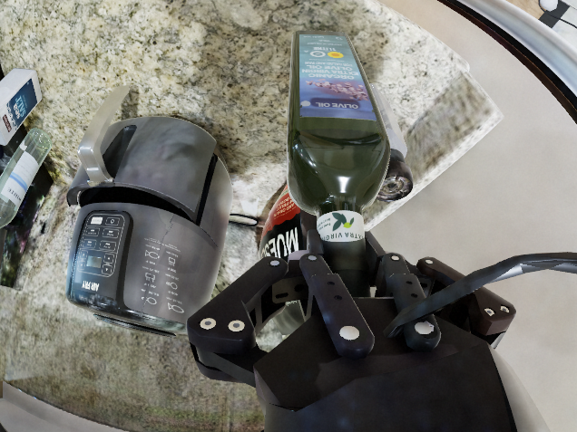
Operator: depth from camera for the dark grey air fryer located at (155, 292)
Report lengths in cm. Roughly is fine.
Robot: around 29 cm
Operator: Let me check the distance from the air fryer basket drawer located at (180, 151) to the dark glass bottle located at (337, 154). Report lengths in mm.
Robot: around 254 mm
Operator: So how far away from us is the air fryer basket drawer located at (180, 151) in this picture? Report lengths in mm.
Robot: around 327 mm
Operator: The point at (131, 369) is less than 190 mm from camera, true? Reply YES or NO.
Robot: NO
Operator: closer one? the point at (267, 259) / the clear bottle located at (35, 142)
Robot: the point at (267, 259)
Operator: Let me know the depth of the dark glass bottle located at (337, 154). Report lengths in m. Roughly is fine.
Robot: around 0.15 m
